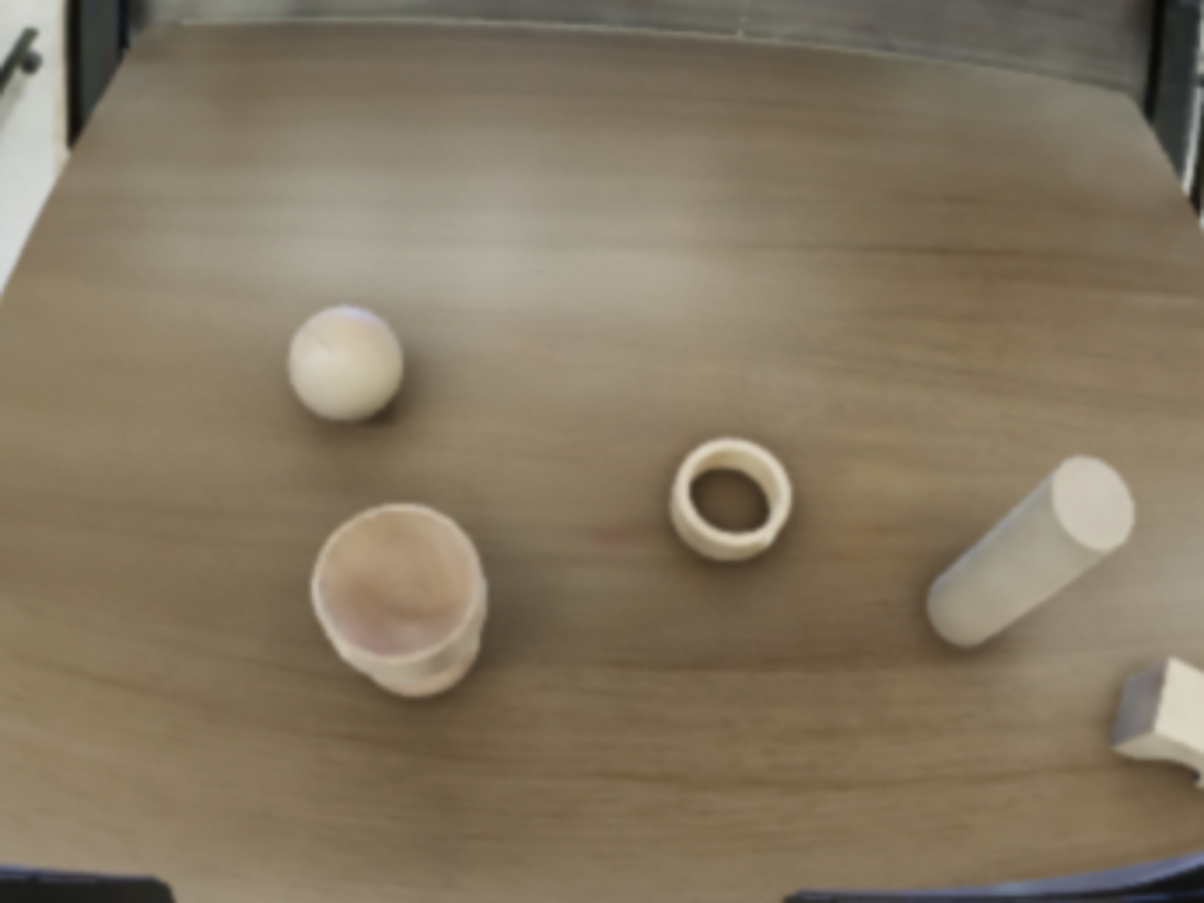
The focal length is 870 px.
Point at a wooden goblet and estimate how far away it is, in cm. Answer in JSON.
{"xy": [386, 628], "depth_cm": 24.2}
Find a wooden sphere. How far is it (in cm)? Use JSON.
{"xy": [358, 351], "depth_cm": 29.4}
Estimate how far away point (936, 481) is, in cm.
30.8
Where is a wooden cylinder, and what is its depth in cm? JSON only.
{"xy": [1086, 488], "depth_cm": 20.7}
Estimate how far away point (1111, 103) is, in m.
0.455
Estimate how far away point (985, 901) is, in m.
0.046
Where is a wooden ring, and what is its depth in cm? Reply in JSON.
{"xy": [701, 533], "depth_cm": 28.2}
